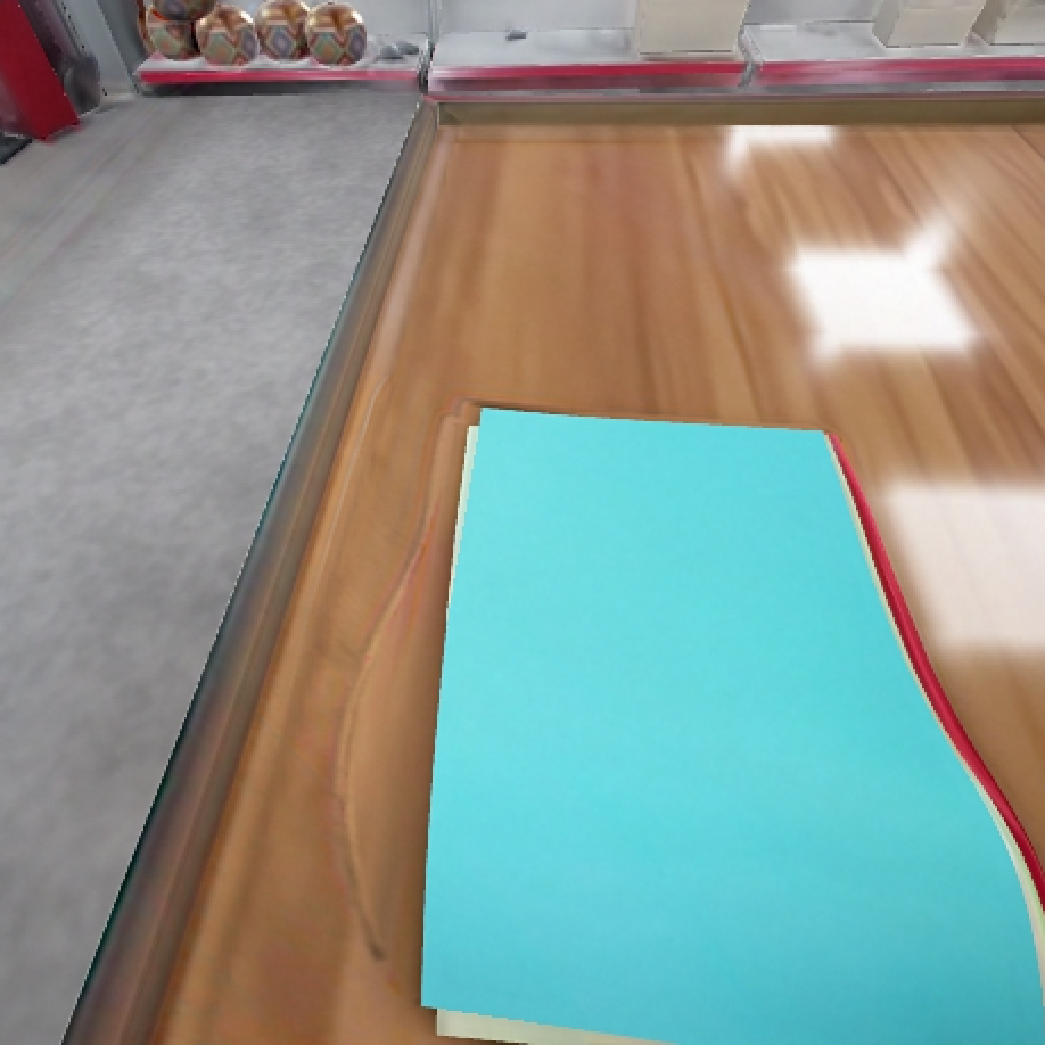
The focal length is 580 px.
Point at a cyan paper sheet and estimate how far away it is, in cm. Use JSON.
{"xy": [738, 743], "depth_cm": 24.4}
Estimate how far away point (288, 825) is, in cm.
25.5
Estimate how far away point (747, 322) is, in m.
0.438
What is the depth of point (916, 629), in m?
0.294
